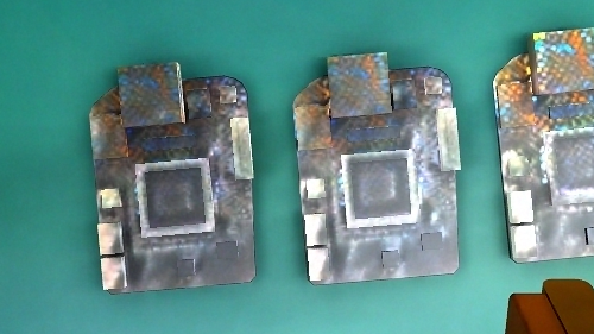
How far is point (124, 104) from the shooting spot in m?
0.209

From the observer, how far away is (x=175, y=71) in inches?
8.21

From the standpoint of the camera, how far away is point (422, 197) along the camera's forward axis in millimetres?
214

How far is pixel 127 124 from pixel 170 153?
0.52 inches

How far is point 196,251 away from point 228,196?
0.016 m

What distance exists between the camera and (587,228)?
21.2 centimetres

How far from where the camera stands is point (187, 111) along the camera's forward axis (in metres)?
0.215

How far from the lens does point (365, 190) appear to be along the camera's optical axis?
0.696 ft

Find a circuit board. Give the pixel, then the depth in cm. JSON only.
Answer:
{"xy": [577, 207], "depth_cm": 21.4}

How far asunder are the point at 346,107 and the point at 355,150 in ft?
0.040

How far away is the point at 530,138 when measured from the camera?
21.4 centimetres

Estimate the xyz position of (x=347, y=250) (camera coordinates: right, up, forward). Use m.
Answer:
(0.012, -0.021, 0.214)

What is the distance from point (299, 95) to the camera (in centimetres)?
21.4

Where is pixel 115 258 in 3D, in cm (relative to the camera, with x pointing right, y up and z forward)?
(-4.4, -2.2, 21.1)
